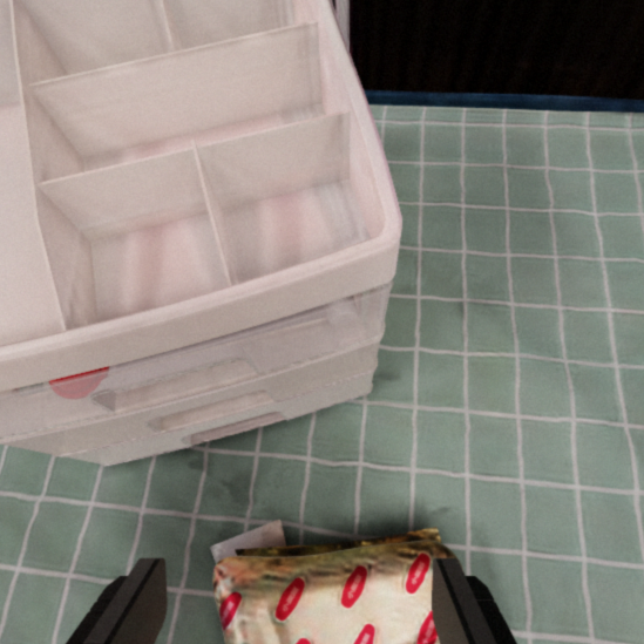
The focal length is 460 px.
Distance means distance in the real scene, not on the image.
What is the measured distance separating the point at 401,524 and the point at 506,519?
75mm

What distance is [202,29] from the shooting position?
23.1 cm

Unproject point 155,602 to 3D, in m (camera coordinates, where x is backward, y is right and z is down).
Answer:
(-0.137, -0.050, 0.084)

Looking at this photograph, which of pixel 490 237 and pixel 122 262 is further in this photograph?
pixel 490 237

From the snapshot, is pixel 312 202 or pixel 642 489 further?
pixel 642 489

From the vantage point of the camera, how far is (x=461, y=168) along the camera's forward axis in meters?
0.44

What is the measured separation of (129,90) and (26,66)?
3.9cm

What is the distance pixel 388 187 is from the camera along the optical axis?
163 millimetres

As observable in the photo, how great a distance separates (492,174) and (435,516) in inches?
12.29

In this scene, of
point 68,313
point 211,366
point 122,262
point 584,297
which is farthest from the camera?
point 584,297

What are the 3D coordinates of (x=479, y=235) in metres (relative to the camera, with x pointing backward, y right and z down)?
(-0.414, 0.141, -0.078)

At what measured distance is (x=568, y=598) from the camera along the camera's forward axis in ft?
0.99

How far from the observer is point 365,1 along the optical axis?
556 mm

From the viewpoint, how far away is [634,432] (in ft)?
1.11

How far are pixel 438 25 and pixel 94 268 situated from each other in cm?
53.5

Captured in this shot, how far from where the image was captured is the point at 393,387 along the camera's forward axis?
14.31 inches

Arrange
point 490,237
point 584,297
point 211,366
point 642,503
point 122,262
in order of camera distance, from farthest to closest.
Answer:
point 490,237 → point 584,297 → point 642,503 → point 211,366 → point 122,262

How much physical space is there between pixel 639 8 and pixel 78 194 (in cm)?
57.4

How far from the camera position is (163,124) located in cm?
21.6

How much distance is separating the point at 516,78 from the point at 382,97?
0.21 m

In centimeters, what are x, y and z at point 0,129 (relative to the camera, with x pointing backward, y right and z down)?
(-23.2, -15.9, -9.5)

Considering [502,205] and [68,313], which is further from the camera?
[502,205]

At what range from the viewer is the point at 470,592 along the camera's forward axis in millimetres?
125
